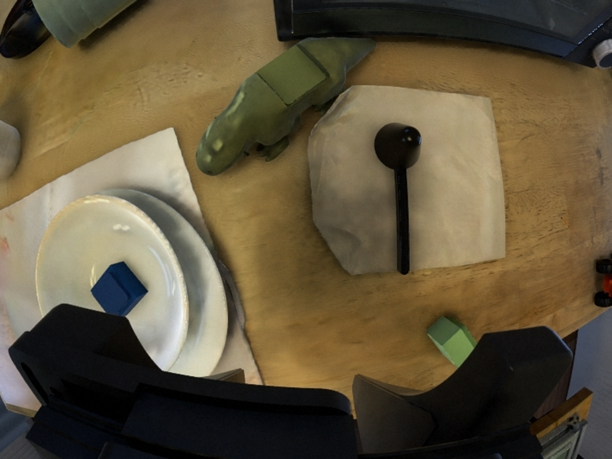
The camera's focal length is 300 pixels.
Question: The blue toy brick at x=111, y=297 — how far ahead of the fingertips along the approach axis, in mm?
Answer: Estimated 45 millimeters.

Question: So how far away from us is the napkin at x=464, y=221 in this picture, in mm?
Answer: The depth is 219 millimeters.

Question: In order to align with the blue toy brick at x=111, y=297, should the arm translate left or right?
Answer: Left, no doubt.

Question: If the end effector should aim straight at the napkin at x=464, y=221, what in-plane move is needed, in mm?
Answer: 130 millimeters to the right and 51 millimeters up, roughly.

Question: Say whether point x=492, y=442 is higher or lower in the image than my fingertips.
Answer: Point x=492, y=442 is lower in the image.

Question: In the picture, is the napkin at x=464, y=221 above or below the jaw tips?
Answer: In the picture, the napkin at x=464, y=221 is above the jaw tips.

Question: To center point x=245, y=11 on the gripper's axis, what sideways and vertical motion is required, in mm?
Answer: 51 millimeters to the left and 224 millimeters up, then it's aligned.

